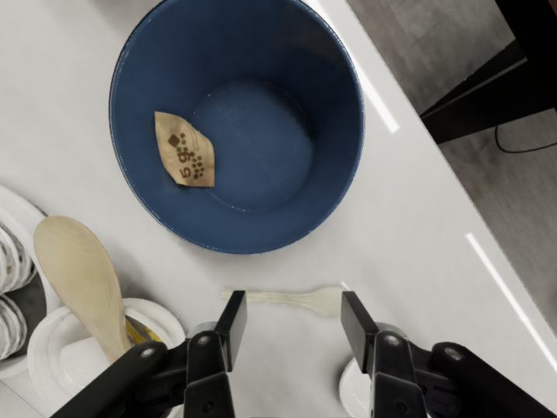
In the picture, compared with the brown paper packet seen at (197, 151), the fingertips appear lower.
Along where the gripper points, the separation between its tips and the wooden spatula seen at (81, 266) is 42 millimetres.
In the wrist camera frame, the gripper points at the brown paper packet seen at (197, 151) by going up.
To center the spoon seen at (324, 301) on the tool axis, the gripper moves 38 millimetres right and 53 millimetres down.
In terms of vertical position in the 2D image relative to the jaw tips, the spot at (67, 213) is further up.
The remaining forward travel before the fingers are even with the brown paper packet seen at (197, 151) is 78 millimetres.
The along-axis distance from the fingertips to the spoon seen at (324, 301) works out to 87 millimetres.
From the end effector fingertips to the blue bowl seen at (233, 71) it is 198 millimetres.
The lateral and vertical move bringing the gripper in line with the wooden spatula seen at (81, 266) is 174 millimetres left and 7 millimetres up.
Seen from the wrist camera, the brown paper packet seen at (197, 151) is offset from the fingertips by 84 millimetres left.
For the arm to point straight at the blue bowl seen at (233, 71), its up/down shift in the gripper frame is 170 millimetres up.
